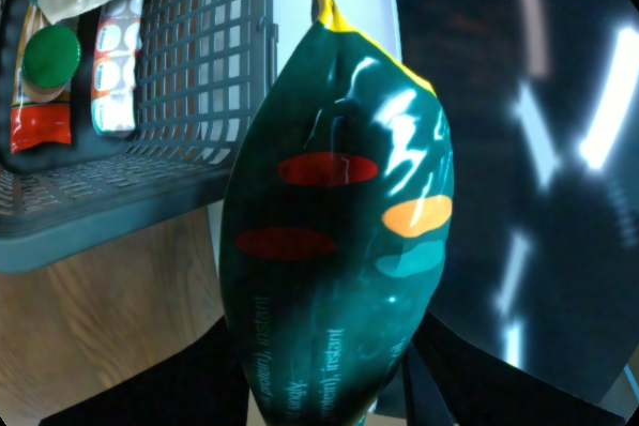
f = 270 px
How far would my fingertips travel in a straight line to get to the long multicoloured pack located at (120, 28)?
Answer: 15.7 inches
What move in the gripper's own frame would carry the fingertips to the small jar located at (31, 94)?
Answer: Left by 12.0 inches, up by 4.9 inches and forward by 3.4 inches
